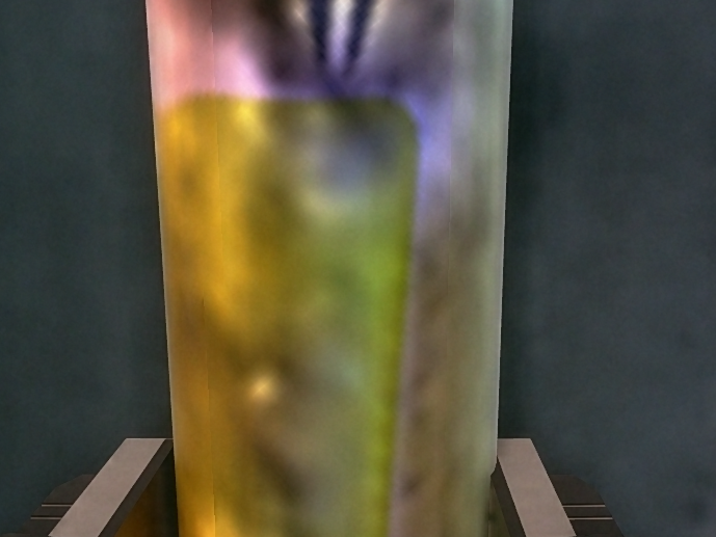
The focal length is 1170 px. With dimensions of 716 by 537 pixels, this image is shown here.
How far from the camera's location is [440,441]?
0.123 meters

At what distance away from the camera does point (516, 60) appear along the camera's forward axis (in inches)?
5.72

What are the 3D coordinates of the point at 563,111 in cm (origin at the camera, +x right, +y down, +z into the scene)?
(2.6, -2.0, 14.7)

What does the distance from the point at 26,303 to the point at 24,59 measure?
0.032 meters

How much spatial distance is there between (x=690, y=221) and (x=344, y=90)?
0.201 ft

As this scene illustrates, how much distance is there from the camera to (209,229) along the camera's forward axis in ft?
0.385

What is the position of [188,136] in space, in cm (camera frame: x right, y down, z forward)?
(-1.7, -1.3, 11.6)

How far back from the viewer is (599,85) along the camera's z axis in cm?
14.6

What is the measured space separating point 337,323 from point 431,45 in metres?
0.028

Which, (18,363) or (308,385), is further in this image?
(18,363)

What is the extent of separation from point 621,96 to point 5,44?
77 mm

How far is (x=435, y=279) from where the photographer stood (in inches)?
4.64

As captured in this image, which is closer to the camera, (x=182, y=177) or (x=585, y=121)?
(x=182, y=177)

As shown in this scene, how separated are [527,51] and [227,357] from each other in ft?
0.182

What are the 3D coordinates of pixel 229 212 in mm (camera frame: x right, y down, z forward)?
(-13, -5, 115)

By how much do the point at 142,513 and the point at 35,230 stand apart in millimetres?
44

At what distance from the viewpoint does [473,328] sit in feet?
0.405

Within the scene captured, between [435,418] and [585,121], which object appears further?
[585,121]

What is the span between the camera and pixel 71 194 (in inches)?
5.97

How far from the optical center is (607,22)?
144 millimetres

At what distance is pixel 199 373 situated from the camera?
0.124 m
